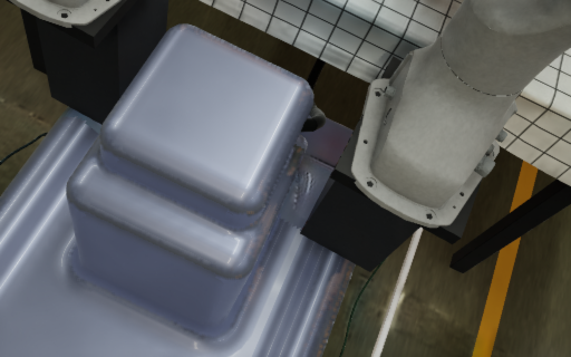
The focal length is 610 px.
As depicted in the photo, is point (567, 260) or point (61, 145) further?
point (567, 260)

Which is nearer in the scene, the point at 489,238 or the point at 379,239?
the point at 379,239

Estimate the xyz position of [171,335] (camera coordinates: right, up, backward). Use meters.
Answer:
(-0.180, -0.247, -0.965)

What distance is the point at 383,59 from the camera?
93.5 cm

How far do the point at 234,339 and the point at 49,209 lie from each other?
0.37 meters

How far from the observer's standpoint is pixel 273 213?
772mm

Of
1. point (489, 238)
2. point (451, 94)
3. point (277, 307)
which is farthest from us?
point (489, 238)

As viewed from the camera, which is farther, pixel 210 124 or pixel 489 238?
pixel 489 238

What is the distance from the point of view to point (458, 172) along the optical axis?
27.13 inches

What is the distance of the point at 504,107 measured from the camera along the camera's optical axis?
0.68 metres

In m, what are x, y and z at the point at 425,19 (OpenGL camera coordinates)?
(0.206, 0.234, -0.903)

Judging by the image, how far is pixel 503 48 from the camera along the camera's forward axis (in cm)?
59.5

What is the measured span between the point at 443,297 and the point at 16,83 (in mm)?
1177

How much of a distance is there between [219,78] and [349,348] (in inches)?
34.05

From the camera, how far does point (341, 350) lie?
138.9 cm

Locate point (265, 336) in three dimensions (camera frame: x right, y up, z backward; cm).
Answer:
(-3.2, -25.8, -100.1)

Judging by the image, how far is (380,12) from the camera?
888 millimetres

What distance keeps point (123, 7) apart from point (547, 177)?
138.0cm

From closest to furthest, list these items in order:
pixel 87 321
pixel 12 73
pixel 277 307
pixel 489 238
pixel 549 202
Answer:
pixel 87 321 < pixel 277 307 < pixel 549 202 < pixel 489 238 < pixel 12 73

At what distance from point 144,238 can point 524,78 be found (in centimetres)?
46.0

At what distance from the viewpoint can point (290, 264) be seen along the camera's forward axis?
106.6 centimetres

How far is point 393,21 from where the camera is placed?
34.88 inches

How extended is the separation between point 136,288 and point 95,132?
319 mm
